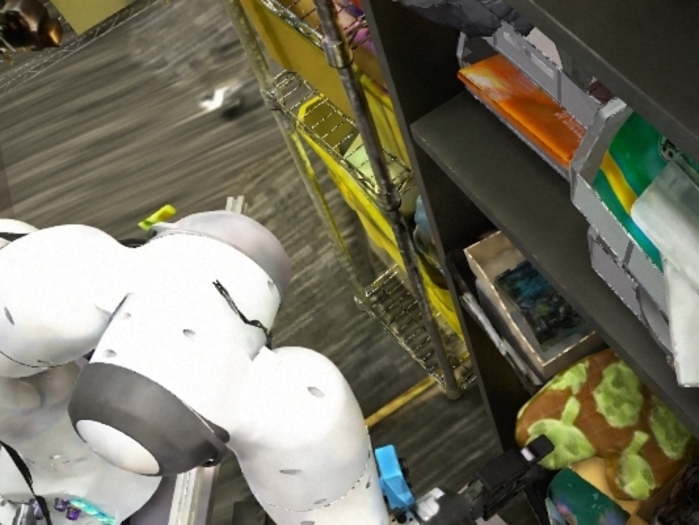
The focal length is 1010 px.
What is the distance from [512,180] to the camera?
1.094 meters

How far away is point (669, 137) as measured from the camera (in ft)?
2.067

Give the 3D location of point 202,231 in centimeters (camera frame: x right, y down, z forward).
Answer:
(-11.2, -2.4, 77.0)

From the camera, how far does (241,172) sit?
2.718 meters

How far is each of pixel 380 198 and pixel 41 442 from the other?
67.7cm

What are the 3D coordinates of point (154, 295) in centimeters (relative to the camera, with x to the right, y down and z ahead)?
(-14.3, 2.4, 73.5)

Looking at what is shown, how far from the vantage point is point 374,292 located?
2353 millimetres

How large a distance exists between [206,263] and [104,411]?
0.438 feet

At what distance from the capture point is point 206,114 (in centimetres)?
287.7

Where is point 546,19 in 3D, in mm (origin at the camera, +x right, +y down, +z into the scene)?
(135, -167, 690)

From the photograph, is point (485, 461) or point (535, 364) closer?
point (535, 364)

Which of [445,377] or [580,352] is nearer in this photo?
[580,352]

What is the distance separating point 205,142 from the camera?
281.6cm

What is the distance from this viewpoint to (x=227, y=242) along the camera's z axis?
2.506 ft

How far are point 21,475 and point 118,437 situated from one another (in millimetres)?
538

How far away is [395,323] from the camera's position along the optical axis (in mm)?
2335

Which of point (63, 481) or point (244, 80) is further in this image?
point (244, 80)

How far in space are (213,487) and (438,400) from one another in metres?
1.005

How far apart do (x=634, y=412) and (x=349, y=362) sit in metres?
1.191

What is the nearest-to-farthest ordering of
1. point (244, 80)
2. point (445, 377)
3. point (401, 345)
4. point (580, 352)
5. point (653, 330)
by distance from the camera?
point (653, 330) → point (580, 352) → point (445, 377) → point (401, 345) → point (244, 80)

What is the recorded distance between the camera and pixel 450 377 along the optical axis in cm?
208.8

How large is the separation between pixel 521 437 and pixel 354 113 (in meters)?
0.502

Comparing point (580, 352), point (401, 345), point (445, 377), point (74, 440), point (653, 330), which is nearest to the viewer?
point (653, 330)
